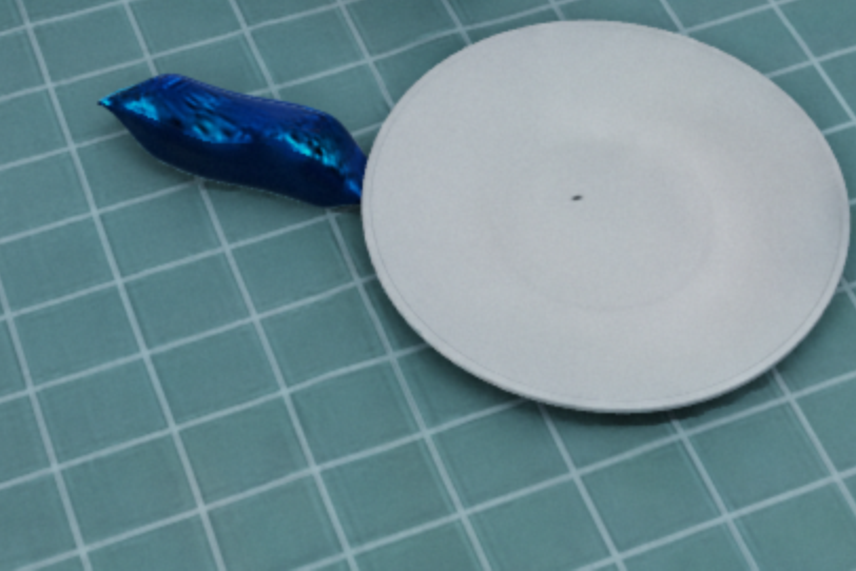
How wide must the gripper open to fit around the blue snack packet (millimeters)? 40 millimetres.
I'm curious how wide the white plate is. (in millimeters) 204 millimetres.
How distant is the blue snack packet near (304, 152) from the white plate near (566, 184) (millimeters)? 117 millimetres.
Tell me how long the blue snack packet is, end to end. (in millimeters) 120 millimetres.
